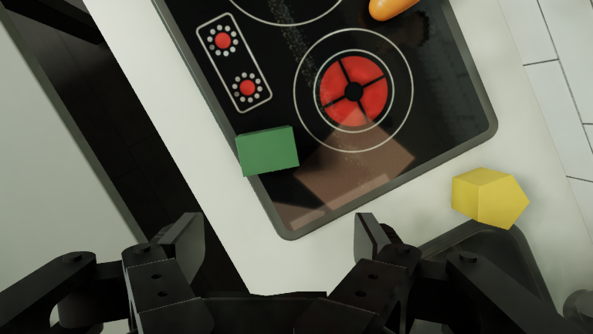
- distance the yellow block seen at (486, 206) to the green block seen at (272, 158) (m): 0.154
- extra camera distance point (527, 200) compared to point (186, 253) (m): 0.126
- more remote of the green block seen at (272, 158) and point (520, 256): point (520, 256)
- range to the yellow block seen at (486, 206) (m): 0.263
